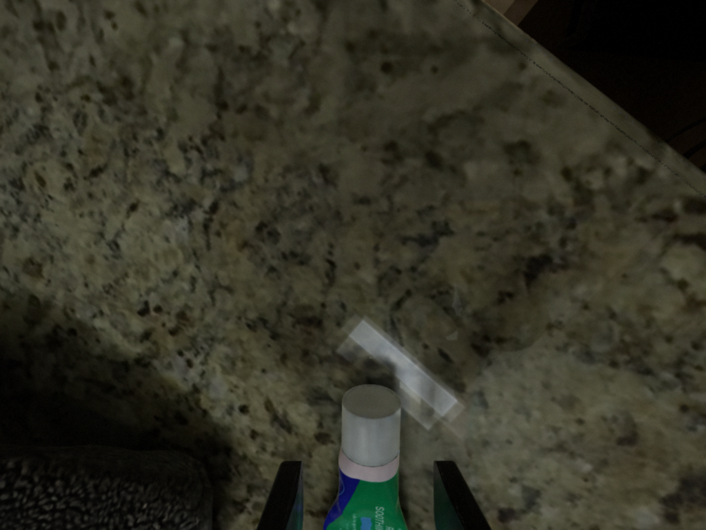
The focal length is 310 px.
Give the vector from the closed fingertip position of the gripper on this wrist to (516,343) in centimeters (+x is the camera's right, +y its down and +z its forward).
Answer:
(5.8, -4.2, 1.8)

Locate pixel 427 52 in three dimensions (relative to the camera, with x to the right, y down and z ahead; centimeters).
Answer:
(2.8, -7.8, 11.5)

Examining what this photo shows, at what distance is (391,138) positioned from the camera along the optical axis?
12.0 cm

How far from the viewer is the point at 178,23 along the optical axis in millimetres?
127

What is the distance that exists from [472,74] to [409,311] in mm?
91

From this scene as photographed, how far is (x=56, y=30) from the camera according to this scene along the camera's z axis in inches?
5.31

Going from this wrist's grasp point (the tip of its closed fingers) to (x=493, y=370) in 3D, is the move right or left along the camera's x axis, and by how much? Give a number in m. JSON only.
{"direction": "right", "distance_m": 0.051}

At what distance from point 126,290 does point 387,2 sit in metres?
0.161

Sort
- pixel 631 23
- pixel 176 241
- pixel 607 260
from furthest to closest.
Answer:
pixel 631 23, pixel 176 241, pixel 607 260

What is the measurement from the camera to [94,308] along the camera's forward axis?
0.479ft

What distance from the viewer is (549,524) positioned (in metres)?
0.126

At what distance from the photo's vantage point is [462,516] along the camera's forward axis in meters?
0.077

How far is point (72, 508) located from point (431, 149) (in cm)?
17.4

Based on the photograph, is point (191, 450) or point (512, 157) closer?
point (512, 157)

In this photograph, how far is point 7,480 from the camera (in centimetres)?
9.8

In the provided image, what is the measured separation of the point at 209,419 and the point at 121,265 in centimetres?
8.1

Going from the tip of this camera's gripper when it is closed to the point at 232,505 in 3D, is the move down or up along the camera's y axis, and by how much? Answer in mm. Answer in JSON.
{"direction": "down", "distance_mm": 40}

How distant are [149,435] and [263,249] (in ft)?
0.351

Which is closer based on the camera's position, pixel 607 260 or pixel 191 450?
pixel 607 260

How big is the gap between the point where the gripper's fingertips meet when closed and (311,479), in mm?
49

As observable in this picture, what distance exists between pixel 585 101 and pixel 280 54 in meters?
0.113

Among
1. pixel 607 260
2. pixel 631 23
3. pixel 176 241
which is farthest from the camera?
pixel 631 23

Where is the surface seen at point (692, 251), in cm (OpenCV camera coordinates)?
(11.9, -0.5, 11.0)

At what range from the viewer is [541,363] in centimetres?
12.1

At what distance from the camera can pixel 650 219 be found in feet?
0.363

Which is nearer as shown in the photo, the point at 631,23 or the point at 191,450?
the point at 191,450

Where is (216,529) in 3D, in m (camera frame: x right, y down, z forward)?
(-0.065, 0.126, 0.149)
